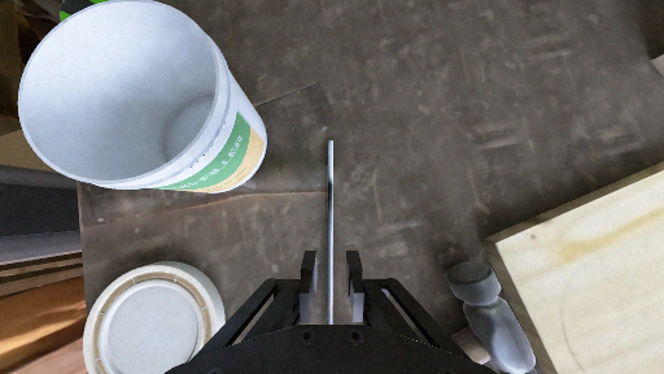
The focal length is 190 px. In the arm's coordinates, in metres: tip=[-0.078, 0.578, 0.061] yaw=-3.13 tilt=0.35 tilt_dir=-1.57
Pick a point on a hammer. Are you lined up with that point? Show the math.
Hammer: pixel (472, 279)
Going straight down, the gripper lands at: (331, 243)
Gap right in the image: about 0.110 m
Gap up in the image: about -0.021 m
Image right, in the arm's axes = (cos(yaw), sin(yaw)) = (cos(-3.13), sin(-3.13)) = (-1.000, -0.012)
Image up, in the arm's axes = (-sin(yaw), cos(yaw)) = (0.012, -1.000)
Move = gap right * image right + gap up * image up = 0.110 * (-1.000, -0.012) + (-0.021) * (0.012, -1.000) = (-0.110, 0.020) m
New position = tip + move = (-0.078, 0.578) + (-0.110, 0.020) = (-0.188, 0.598) m
Distance to move = sqrt((-0.110)^2 + 0.020^2) = 0.112 m
Lined up (within 0.02 m)? 0.112 >= 0.02, so no
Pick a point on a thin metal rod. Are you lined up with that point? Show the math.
Thin metal rod: pixel (331, 238)
Going straight down, the gripper lands at: (331, 243)
Gap right in the image: about 0.000 m
Gap up in the image: about 0.006 m
Image right, in the arm's axes = (cos(yaw), sin(yaw)) = (cos(-3.13), sin(-3.13)) = (-1.000, -0.012)
Image up, in the arm's axes = (-sin(yaw), cos(yaw)) = (0.012, -1.000)
Move = gap right * image right + gap up * image up = 0.000 * (-1.000, -0.012) + 0.006 * (0.012, -1.000) = (0.000, -0.006) m
New position = tip + move = (-0.078, 0.578) + (0.000, -0.006) = (-0.078, 0.572) m
Distance to move = sqrt(0.000^2 + (-0.006)^2) = 0.006 m
Lined up (within 0.02 m)? 0.006 < 0.02, so yes
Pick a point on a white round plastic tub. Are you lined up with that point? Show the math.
White round plastic tub: pixel (184, 114)
Going straight down, the gripper lands at: (331, 243)
Gap right in the image: about -0.146 m
Gap up in the image: about 0.125 m
Image right, in the arm's axes = (cos(yaw), sin(yaw)) = (cos(-3.13), sin(-3.13)) = (-1.000, -0.012)
Image up, in the arm's axes = (-sin(yaw), cos(yaw)) = (0.012, -1.000)
Move = gap right * image right + gap up * image up = -0.146 * (-1.000, -0.012) + 0.125 * (0.012, -1.000) = (0.147, -0.123) m
New position = tip + move = (-0.078, 0.578) + (0.147, -0.123) = (0.069, 0.455) m
Distance to move = sqrt(0.147^2 + (-0.123)^2) = 0.192 m
Lined up (within 0.02 m)? 0.192 >= 0.02, so no
